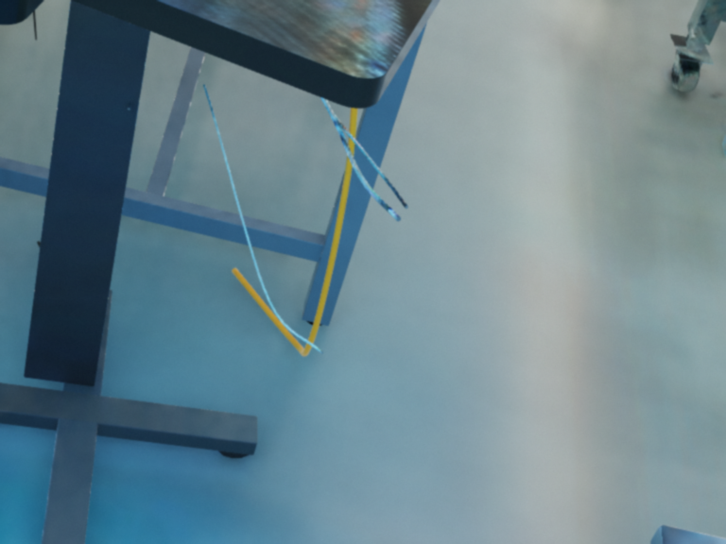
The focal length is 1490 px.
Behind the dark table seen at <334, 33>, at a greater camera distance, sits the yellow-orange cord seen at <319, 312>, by 0.82 meters.
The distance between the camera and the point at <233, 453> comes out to 2.38 meters.
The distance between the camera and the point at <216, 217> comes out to 2.54 meters.
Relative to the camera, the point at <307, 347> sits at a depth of 2.46 meters.
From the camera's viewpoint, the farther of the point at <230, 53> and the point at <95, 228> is the point at <95, 228>.
